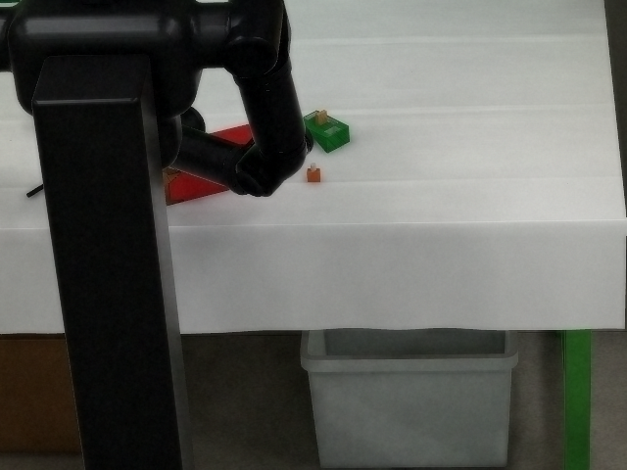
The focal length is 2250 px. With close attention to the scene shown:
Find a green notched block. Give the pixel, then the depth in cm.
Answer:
(334, 129), 415.7 cm

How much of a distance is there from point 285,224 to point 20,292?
1.658 feet

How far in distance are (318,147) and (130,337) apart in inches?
32.04

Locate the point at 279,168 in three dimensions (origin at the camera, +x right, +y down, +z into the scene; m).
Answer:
(-0.054, -0.105, 3.582)

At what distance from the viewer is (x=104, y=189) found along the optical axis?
3324mm

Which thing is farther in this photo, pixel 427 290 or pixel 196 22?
pixel 427 290

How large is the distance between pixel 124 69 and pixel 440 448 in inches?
63.39

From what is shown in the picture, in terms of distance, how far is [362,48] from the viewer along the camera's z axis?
446.7cm

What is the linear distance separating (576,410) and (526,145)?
0.613 meters

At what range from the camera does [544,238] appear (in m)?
3.925

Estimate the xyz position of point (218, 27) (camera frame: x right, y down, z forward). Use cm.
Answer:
(-14.2, -31.1, 337.6)

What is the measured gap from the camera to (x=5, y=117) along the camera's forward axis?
4.318 m

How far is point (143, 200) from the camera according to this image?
10.930 ft

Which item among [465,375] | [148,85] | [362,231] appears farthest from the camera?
[465,375]

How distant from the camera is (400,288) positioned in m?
3.997

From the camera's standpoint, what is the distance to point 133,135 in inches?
128.75

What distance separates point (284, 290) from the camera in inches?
158.08
